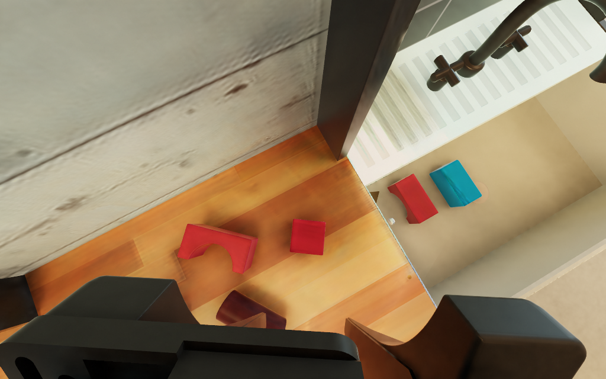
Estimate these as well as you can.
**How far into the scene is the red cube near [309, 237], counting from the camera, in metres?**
0.191 metres

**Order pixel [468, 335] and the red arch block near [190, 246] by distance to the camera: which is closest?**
Pixel [468, 335]

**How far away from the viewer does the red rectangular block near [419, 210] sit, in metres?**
0.288 metres

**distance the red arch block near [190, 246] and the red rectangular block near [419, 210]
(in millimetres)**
268 millimetres

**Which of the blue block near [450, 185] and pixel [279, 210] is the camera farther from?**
The blue block near [450, 185]

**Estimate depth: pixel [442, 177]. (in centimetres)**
30.0 centimetres

